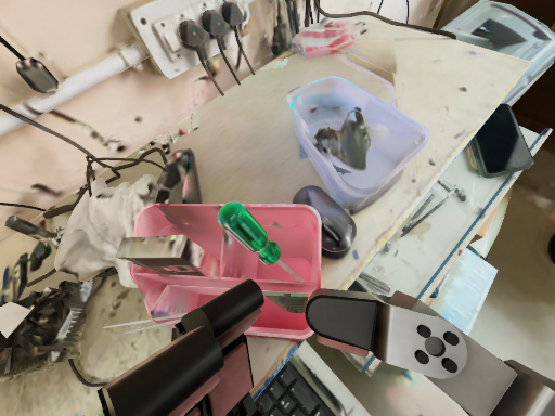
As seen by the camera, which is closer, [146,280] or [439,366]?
[439,366]

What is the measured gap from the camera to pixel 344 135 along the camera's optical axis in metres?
0.303

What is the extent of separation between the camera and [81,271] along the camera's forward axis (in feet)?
0.942

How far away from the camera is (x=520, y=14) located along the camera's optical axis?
0.656 m

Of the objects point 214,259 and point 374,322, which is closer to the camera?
point 374,322

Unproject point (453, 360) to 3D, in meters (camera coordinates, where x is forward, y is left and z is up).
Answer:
(0.074, -0.059, -0.051)

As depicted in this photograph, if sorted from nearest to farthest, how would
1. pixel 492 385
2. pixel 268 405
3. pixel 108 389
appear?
pixel 108 389
pixel 492 385
pixel 268 405

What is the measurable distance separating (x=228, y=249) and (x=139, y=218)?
7.8 cm

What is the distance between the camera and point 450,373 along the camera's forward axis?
0.073m

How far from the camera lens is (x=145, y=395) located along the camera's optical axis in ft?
0.173

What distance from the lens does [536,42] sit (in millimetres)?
589

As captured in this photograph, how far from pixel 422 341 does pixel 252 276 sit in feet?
0.673

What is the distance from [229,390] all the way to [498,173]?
0.538m

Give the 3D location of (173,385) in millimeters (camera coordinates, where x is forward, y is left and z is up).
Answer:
(56, 26, -45)

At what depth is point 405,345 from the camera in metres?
0.077

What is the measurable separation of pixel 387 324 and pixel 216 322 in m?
0.063

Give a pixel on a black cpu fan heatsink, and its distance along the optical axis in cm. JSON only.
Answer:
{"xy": [33, 358], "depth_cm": 23.1}

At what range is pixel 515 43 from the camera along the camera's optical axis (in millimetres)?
597
